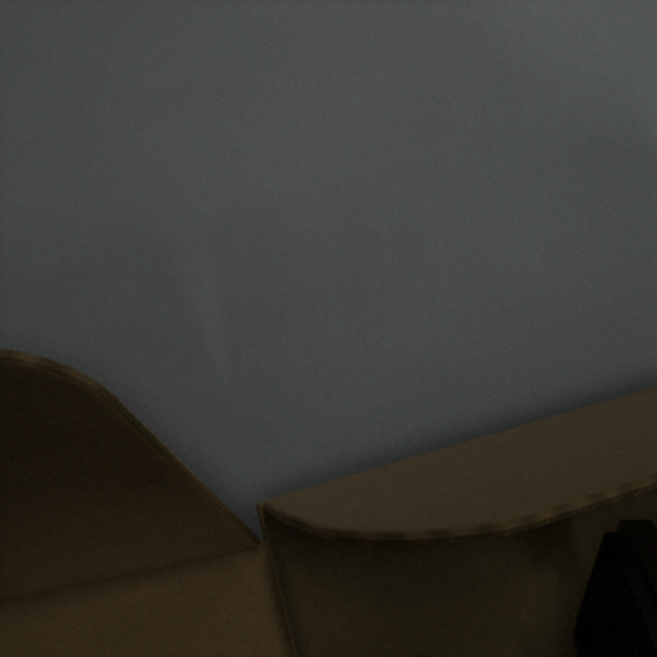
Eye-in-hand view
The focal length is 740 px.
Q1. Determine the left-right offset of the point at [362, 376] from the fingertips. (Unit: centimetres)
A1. Something like 1.3cm to the right.

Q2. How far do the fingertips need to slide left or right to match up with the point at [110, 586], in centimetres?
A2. It's 2.4cm to the left.

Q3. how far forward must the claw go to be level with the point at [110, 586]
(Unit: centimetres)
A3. About 0.6cm, forward only.

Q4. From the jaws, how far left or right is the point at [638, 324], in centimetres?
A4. 5.8cm to the right or so.

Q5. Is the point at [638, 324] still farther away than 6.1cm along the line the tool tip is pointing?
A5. no

